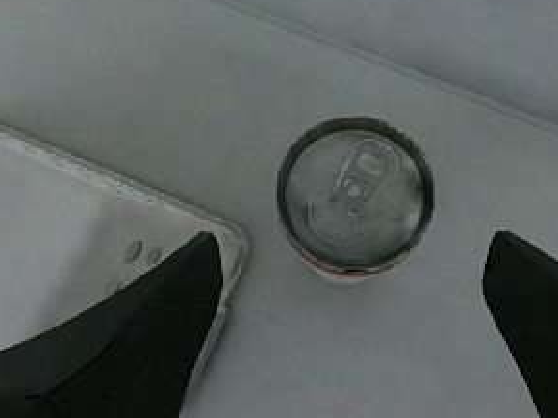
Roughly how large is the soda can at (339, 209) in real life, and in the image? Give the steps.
Real size ~ 5.7 cm
Endpoints: (296, 253), (411, 138)
Size in pixels = sqrt((411 - 296)**2 + (253 - 138)**2) = 163 px
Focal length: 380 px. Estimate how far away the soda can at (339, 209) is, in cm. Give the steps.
Depth = focal length * real size / size in pixels = 380 * 5.7 / 163 = 13.3 cm
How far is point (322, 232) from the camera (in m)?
0.13
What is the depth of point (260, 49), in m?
0.31
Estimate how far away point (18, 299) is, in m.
0.12
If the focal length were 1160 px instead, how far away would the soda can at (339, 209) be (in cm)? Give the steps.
Depth = focal length * real size / size in pixels = 1160 * 5.7 / 163 = 40.6 cm
